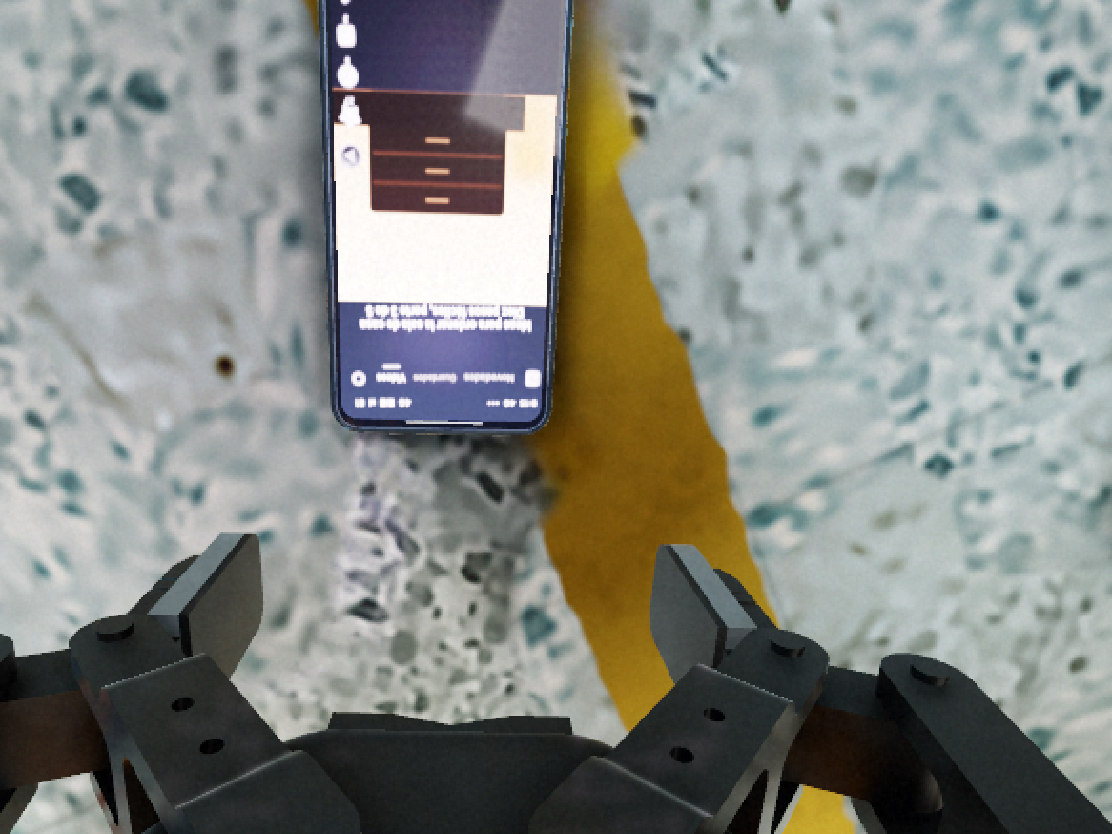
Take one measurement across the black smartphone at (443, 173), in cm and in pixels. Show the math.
Actual size ≈ 7.6 cm
Endpoints: (322, 173), (564, 173)
Apparent size = 564 - 322 = 242 px
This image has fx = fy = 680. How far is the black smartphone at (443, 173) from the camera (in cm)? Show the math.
Distance from the camera = focal length × actual size / apparent size = 680 × 7.6 / 242 = 21.4 cm
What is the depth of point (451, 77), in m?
0.208
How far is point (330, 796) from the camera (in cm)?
6.3
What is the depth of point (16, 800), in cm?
9.7
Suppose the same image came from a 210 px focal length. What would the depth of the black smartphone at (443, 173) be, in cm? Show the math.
Distance from the camera = focal length × actual size / apparent size = 210 × 7.6 / 242 = 6.6 cm
